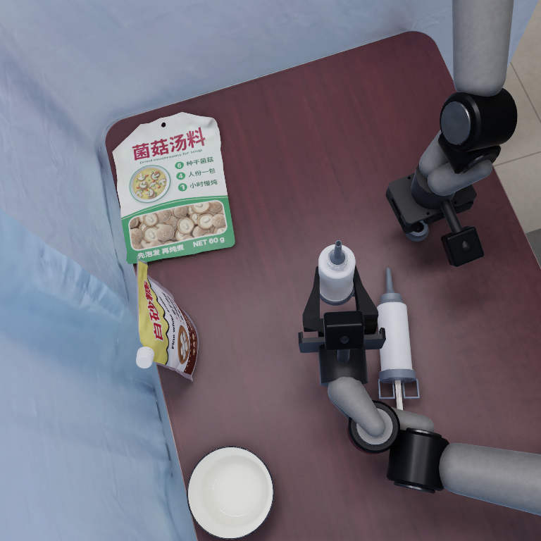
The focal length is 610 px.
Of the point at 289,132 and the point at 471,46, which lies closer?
the point at 471,46

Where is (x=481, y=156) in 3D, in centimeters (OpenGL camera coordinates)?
(24.1, 13.1, -69.8)

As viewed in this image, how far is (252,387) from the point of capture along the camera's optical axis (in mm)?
914

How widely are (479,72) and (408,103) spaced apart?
42.2 cm

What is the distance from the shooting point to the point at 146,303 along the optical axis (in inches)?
30.99

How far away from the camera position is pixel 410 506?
845 mm

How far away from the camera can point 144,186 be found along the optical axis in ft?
3.36

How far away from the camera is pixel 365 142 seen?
1.02 metres

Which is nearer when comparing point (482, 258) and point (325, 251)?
point (325, 251)

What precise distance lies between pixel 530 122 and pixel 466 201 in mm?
1185

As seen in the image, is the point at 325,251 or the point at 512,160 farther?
the point at 512,160

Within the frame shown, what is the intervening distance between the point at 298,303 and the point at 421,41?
0.52 meters

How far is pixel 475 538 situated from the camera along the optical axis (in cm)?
82.5

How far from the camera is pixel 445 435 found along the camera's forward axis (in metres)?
0.87

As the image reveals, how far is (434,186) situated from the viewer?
75.3 centimetres

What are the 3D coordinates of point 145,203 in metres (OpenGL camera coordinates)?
(-0.208, 0.112, -1.013)

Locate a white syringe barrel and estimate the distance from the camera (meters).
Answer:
[336,288], 0.753 meters

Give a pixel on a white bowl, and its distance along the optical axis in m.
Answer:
(232, 474), 0.874 m

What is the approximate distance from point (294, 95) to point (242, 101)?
0.301 ft
